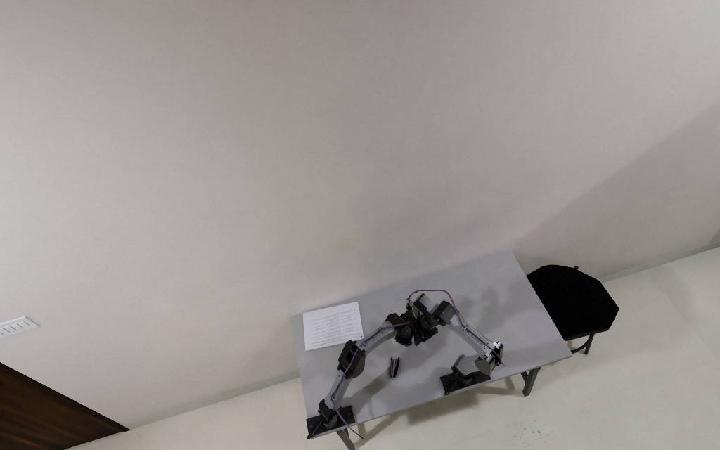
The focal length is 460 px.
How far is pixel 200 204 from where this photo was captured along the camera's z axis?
1.663 m

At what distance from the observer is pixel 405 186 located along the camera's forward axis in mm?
1859

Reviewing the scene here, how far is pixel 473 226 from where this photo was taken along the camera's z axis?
218.3 centimetres

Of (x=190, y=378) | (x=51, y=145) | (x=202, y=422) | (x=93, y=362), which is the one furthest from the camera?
(x=202, y=422)

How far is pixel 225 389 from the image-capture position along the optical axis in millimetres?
2806

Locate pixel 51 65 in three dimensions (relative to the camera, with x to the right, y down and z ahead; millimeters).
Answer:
(-800, -415, 1188)

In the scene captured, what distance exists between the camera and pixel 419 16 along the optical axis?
52.65 inches

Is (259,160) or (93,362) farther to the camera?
(93,362)

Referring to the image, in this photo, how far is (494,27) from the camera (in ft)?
4.676

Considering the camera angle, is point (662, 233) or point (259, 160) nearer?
point (259, 160)

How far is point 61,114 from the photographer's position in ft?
4.236

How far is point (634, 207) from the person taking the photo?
2.411 m

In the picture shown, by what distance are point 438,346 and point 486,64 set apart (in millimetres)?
1269

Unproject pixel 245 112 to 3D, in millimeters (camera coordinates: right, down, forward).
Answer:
(-359, -350, 1430)

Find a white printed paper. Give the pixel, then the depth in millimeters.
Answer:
(329, 329), 2285 millimeters

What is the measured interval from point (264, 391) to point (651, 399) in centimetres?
225.7

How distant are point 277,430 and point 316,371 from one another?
2.775ft

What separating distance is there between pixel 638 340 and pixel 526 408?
812 mm
